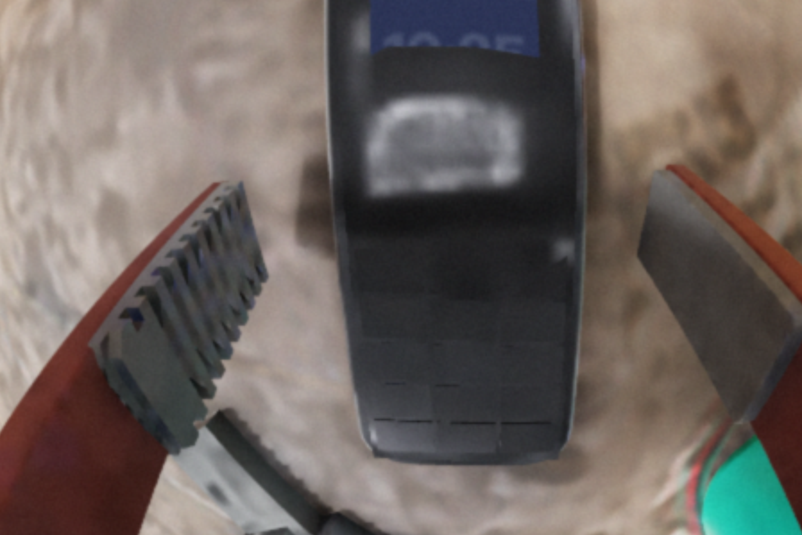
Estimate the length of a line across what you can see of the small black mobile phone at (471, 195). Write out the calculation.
True size ~ 4.6 cm
Opposite edges: (331, 195), (587, 195)
Apparent size = 587 - 331 = 256 px
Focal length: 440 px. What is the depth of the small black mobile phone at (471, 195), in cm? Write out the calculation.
Distance from the camera = focal length * true size / apparent size = 440 * 4.6 / 256 = 7.9 cm
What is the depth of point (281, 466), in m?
0.109
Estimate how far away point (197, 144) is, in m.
0.085
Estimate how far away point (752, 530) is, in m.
0.084
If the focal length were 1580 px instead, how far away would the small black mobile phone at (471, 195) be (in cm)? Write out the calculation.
Distance from the camera = focal length * true size / apparent size = 1580 * 4.6 / 256 = 28.4 cm
